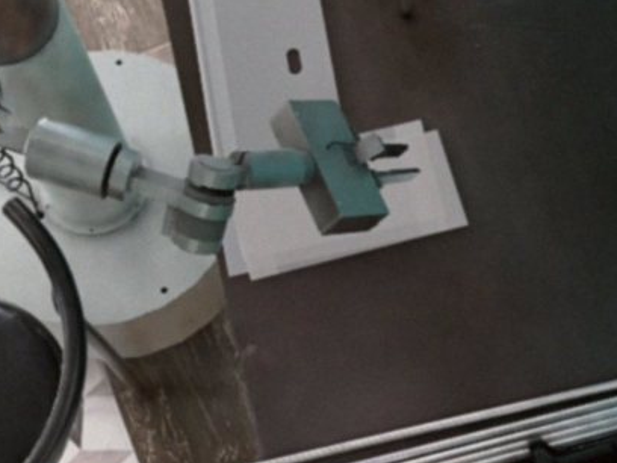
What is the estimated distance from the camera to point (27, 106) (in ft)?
6.650

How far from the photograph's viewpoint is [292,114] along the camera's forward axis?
5.754ft

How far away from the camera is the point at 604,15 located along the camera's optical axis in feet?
6.568

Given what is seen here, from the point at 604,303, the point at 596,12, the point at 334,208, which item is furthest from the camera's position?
the point at 596,12

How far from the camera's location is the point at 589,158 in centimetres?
193.4

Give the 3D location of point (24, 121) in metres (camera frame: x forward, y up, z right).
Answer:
(2.076, 0.155, -0.402)

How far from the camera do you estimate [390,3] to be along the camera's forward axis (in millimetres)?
2029

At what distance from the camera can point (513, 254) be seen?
1.895m

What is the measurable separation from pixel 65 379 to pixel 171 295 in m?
0.491

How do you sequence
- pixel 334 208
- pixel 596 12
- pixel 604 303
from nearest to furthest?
pixel 334 208
pixel 604 303
pixel 596 12

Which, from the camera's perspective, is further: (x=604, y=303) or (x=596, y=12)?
(x=596, y=12)

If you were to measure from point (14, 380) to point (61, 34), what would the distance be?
568 millimetres

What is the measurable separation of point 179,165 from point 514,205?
2.552ft

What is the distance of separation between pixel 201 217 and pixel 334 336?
1.059ft

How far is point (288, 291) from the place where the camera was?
1.898m

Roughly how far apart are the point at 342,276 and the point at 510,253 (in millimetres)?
220

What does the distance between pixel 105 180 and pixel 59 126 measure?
0.081 m

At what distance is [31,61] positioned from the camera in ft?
6.310

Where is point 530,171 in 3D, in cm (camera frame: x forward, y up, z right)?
(193.3, 7.9, 29.3)

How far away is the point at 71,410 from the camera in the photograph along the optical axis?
1.950 m

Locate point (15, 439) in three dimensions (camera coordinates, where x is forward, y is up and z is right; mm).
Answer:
(2176, -312, -439)

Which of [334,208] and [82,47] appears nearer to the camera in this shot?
[334,208]
